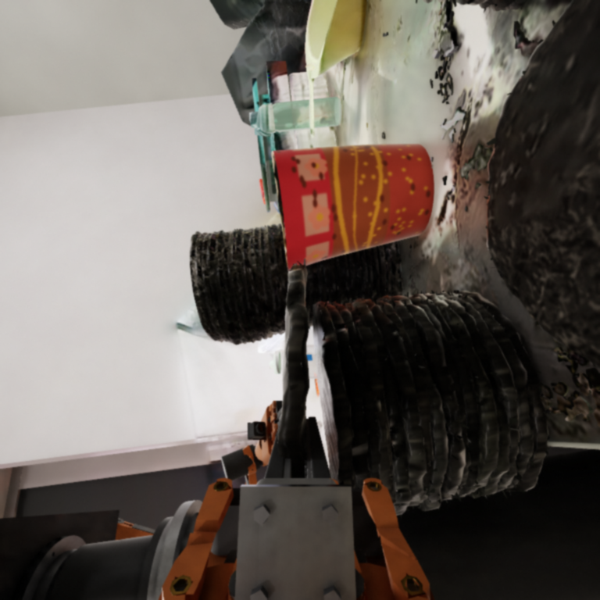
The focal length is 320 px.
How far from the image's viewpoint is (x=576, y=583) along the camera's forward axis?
12.78 inches

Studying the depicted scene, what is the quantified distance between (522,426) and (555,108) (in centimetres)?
22.5

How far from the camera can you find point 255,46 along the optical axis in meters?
1.093

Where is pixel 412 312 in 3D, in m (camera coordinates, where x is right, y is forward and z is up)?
(0.103, 0.296, -0.011)

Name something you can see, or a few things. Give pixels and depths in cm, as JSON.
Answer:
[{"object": "black ridged cylinder", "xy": [508, 351], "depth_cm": 26.6}, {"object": "dark ridged cylinder", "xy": [430, 505], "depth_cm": 27.7}]

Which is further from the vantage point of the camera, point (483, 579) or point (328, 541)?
point (483, 579)

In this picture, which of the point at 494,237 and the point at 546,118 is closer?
the point at 546,118

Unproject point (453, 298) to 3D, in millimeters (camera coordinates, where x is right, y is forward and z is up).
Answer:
(155, 326, 1)

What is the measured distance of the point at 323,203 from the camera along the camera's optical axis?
378mm

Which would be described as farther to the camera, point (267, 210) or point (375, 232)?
point (267, 210)

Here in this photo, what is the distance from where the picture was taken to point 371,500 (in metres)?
0.127

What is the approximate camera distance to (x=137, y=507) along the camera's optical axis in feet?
3.995

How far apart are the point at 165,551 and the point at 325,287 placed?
0.400 meters

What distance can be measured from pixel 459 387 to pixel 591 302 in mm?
103

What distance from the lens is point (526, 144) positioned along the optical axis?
22.8 centimetres

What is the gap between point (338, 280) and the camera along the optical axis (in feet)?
1.783

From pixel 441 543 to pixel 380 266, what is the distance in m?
0.372

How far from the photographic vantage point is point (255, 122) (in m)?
0.842
